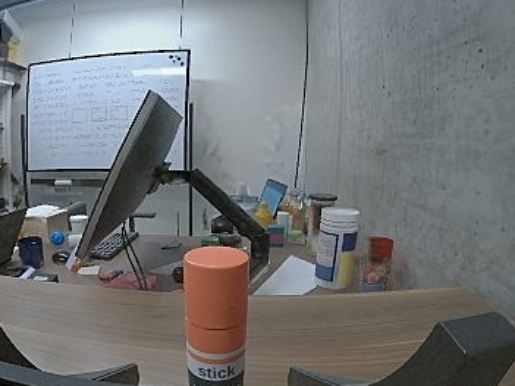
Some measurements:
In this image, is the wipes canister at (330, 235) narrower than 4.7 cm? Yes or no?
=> No
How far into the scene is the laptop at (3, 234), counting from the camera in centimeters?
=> 82.8 cm
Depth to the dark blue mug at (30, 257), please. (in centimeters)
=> 87.6 cm
